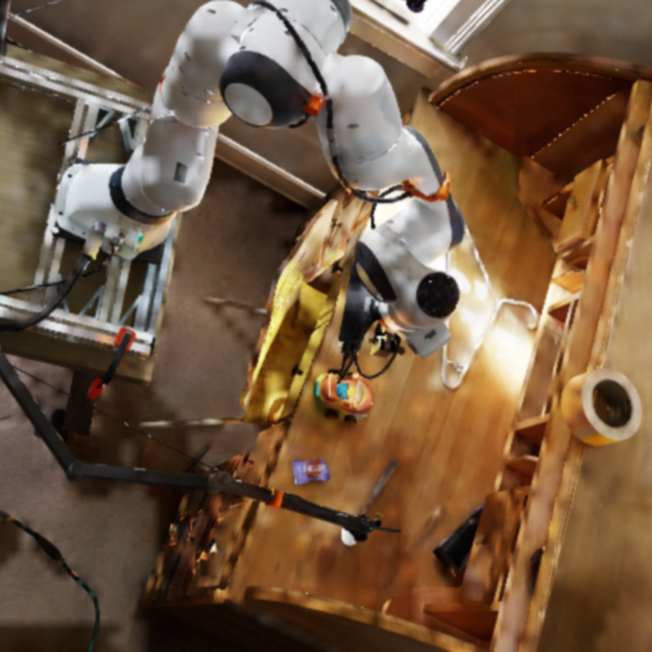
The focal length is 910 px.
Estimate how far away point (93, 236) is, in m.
1.65
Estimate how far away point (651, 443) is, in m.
1.50
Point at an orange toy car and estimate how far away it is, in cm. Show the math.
Position in the image: (345, 398)
Opposite edges: (313, 392), (373, 402)
Size in pixels = sqrt((373 - 313)^2 + (402 - 392)^2) = 61 px
True size ≈ 12.0 cm
Depth = focal length * true size / size in pixels = 910 * 12.0 / 61 = 179.0 cm
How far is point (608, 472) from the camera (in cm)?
145.1
